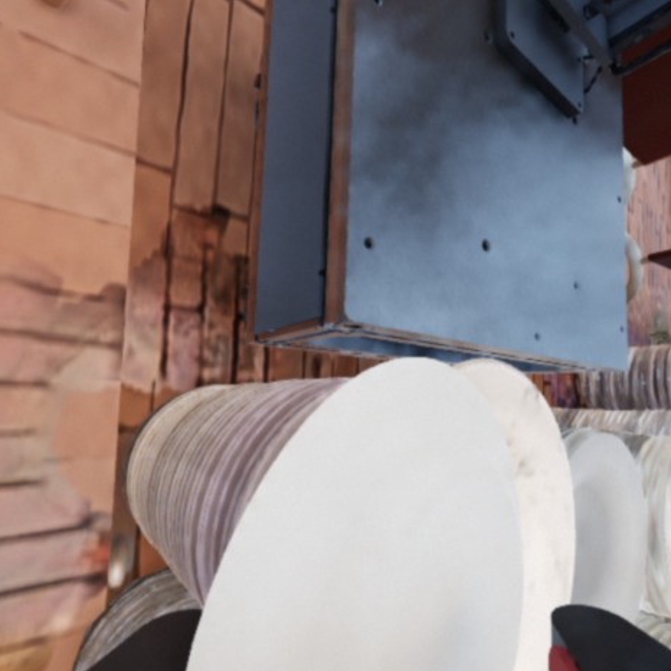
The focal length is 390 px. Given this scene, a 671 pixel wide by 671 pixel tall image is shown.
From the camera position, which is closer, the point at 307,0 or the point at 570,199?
the point at 307,0

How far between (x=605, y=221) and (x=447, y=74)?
1.118ft

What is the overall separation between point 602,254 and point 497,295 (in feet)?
0.885

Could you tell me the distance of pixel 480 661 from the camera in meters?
0.155

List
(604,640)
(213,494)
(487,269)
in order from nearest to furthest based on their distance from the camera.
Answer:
(604,640)
(213,494)
(487,269)

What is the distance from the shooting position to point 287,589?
113mm

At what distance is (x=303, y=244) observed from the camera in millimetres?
336

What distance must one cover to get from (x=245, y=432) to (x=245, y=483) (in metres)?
0.044

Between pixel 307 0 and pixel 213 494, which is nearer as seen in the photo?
pixel 213 494

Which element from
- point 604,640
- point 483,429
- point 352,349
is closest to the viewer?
point 604,640

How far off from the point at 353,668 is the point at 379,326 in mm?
214

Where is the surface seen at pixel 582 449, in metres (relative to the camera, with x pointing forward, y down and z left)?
(0.345, 0.110, -0.234)

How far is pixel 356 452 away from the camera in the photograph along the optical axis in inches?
5.49

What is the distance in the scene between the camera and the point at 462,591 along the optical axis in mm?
151

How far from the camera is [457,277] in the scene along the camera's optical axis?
0.350 meters

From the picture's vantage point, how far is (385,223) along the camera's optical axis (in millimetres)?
308

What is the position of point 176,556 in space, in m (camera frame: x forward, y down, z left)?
(0.313, 0.181, 0.126)

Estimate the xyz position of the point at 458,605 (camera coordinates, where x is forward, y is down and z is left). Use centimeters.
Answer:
(14.7, 11.1, -5.1)

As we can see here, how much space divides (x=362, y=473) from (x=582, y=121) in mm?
606

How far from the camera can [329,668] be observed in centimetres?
11.1

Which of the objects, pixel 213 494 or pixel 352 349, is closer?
pixel 213 494

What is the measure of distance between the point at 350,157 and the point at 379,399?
0.208 meters

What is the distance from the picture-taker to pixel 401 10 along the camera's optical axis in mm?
344
